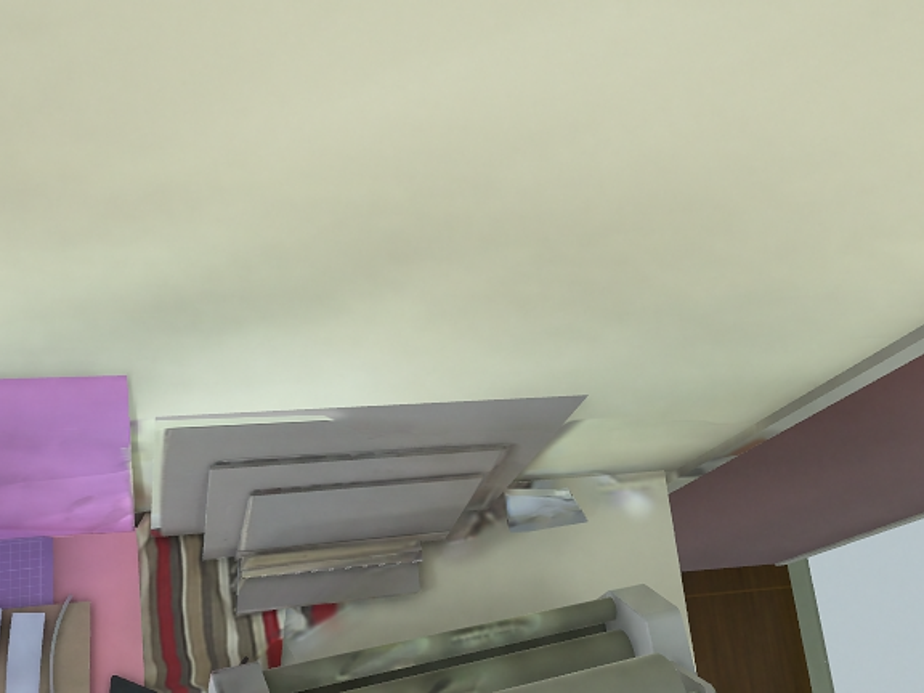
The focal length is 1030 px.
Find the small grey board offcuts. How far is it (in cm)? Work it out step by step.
Position in the image: (336, 589)
Opposite edges: (237, 586), (420, 586)
Size in the image = 420 − 237 = 183 px
Physical size ≈ 21.5 cm
Distance from the camera = focal length × physical size ÷ size in the image = 1030 × 21.5 ÷ 183 = 121.0 cm
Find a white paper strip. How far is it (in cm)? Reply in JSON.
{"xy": [24, 647], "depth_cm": 110.8}
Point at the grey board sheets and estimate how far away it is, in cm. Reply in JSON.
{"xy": [241, 438], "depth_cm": 98.9}
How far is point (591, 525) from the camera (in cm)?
142.2
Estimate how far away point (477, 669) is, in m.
1.10
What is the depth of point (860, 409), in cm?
128.6
